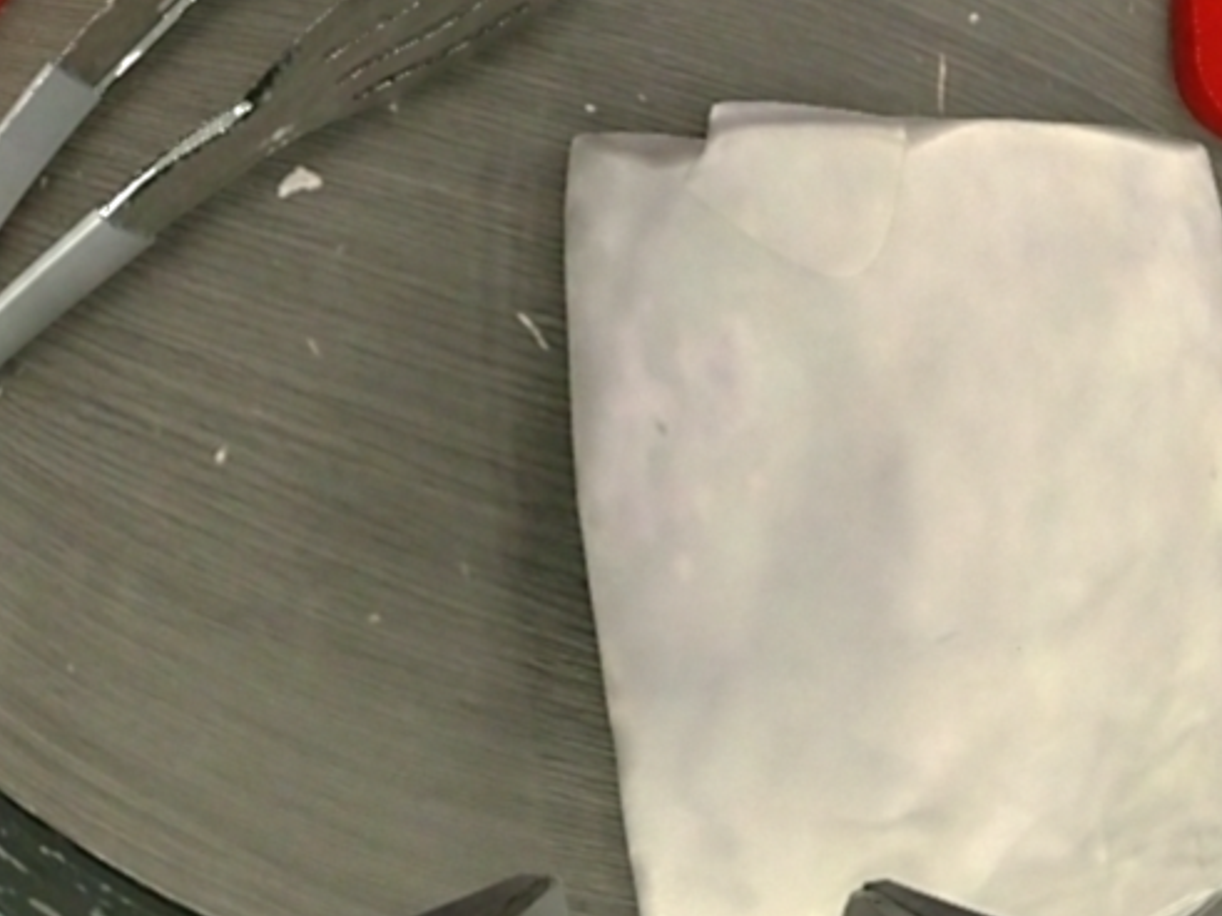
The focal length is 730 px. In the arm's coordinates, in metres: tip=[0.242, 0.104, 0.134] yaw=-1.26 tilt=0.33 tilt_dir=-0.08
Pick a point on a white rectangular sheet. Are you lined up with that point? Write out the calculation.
White rectangular sheet: at (904, 416)
Spot straight below the gripper: (667, 716)
Gap right in the picture ≈ 0.050 m
Gap up in the picture ≈ 0.062 m
Picture right, in the arm's axes = (cos(yaw), sin(yaw)) = (cos(-1.26), sin(-1.26)) = (0.306, -0.952)
Picture up, in the arm's axes = (-sin(yaw), cos(yaw)) = (0.952, 0.306)
Move = gap right × picture right + gap up × picture up = 0.050 × (0.306, -0.952) + 0.062 × (0.952, 0.306) = (0.074, -0.029) m
New position = tip + move = (0.242, 0.104) + (0.074, -0.029) = (0.316, 0.075) m
Length of the move = √(0.074² + (-0.029)²) = 0.079 m
Lined up (within 0.02 m)? 0.079 ≥ 0.02, so no
